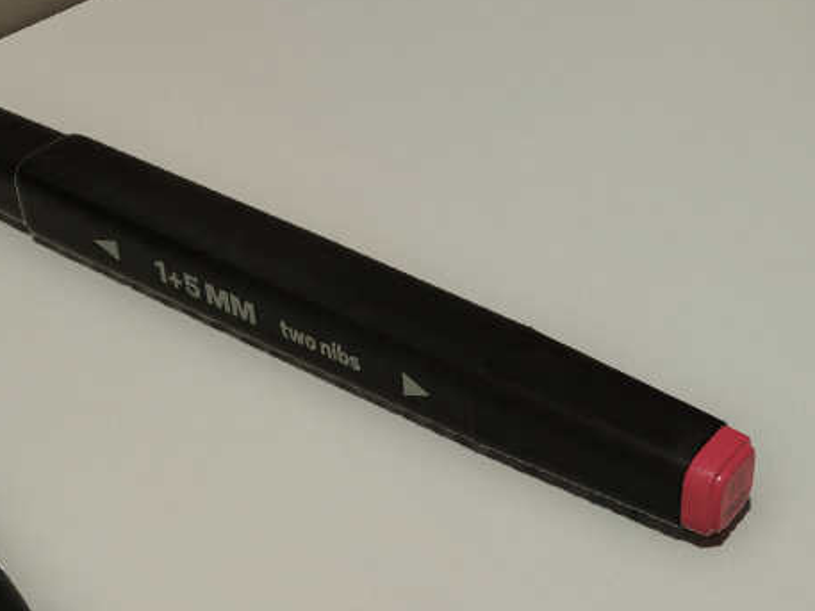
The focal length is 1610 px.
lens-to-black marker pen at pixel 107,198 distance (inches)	9.8
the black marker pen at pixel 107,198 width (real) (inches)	0.7
